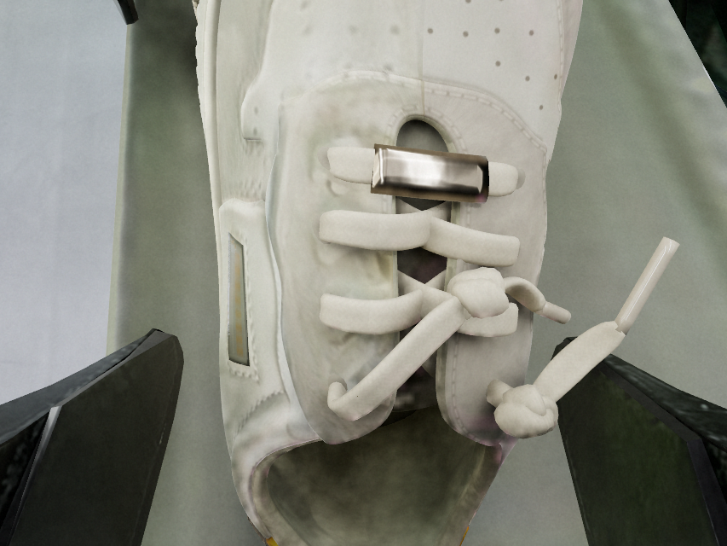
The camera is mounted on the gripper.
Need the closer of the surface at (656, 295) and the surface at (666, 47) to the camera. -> It's the surface at (656, 295).
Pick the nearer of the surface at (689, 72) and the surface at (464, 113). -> The surface at (464, 113) is closest.
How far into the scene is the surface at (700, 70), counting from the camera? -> Estimated at 30.1 centimetres.
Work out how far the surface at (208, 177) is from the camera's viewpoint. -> 24.2 centimetres.
